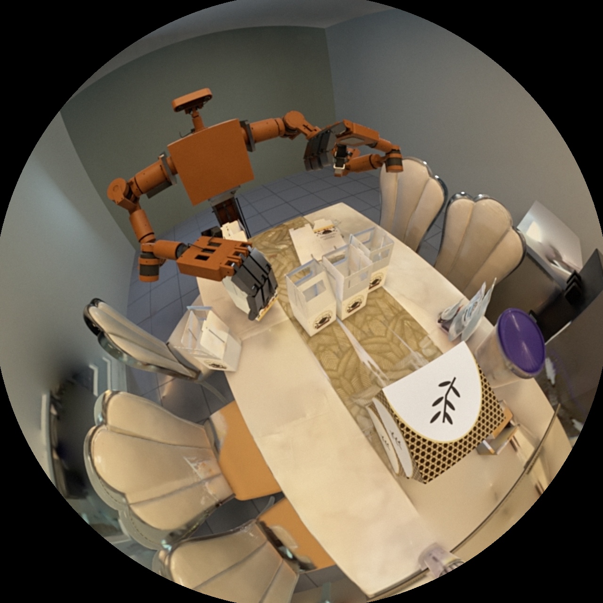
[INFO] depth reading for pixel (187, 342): 0.508 metres
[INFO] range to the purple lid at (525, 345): 0.331 metres
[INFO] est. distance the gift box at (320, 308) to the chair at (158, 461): 0.655 metres
